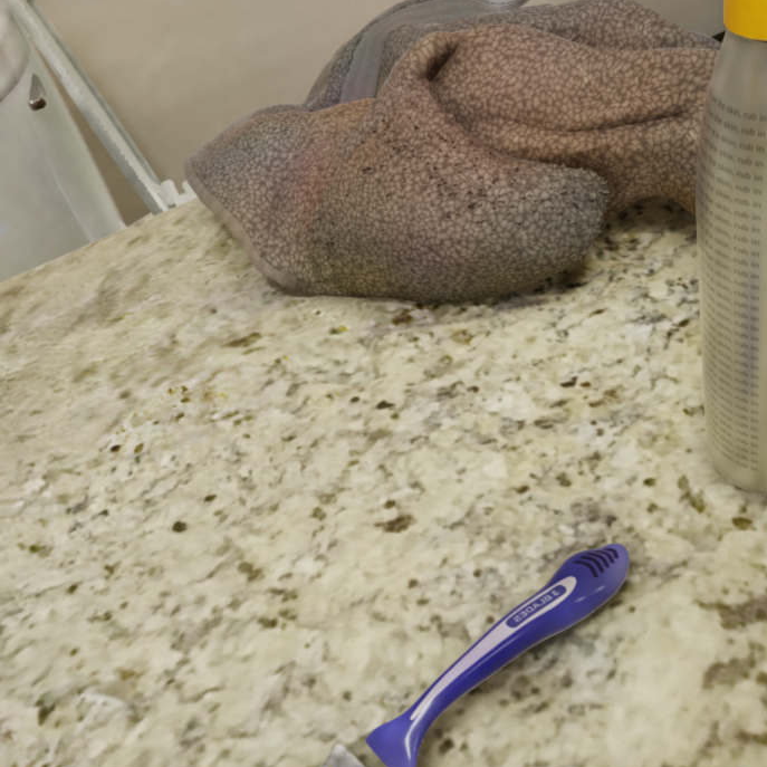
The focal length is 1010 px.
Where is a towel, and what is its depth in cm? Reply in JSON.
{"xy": [381, 180], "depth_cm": 45.0}
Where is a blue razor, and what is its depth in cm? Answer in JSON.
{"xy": [520, 624], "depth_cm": 32.0}
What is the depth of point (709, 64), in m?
0.419
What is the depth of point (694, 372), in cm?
41.2
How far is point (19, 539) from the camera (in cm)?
42.7
